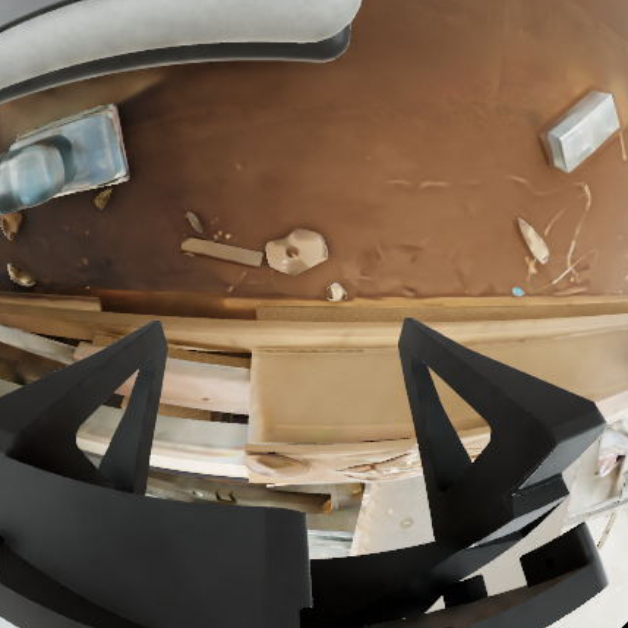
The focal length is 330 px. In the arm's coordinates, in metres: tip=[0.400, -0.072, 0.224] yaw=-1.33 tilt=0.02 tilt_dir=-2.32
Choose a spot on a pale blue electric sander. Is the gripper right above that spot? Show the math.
Pale blue electric sander: at (82, 155)
Going straight down, the gripper lands at: (280, 158)
Offset right in the image: about -0.240 m
Offset up in the image: about 0.031 m
Image right, in the arm's axes = (cos(yaw), sin(yaw)) = (cos(-1.33), sin(-1.33)) = (0.238, -0.971)
Image up, in the arm's axes = (-sin(yaw), cos(yaw)) = (0.971, 0.238)
Move = offset right * image right + offset up * image up = -0.240 * (0.238, -0.971) + 0.031 * (0.971, 0.238) = (-0.027, 0.240) m
New position = tip + move = (0.400, -0.072) + (-0.027, 0.240) = (0.373, 0.168) m
Distance to move = sqrt((-0.027)^2 + 0.240^2) = 0.242 m
Lined up (within 0.02 m)? 0.242 >= 0.02, so no
